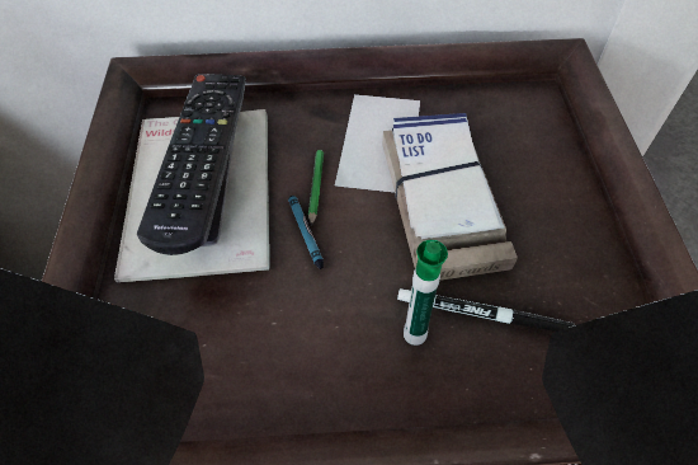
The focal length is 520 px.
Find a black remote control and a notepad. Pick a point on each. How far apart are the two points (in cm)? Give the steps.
Black remote control: pixel (204, 145), depth ≈ 44.4 cm
Notepad: pixel (443, 149), depth ≈ 48.0 cm
Difference across the image ≈ 20.8 cm
Depth difference = 48.0 − 44.4 = 3.6 cm
Straight-line distance = √(difference across the image² + depth difference²) = √(20.8² + 3.6²) = 21.1 cm
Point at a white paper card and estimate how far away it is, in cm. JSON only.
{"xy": [358, 168], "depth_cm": 49.8}
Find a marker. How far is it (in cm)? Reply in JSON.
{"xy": [476, 309], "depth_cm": 40.5}
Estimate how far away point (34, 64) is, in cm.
59.3
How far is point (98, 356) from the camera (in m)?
0.063
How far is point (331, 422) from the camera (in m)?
0.368
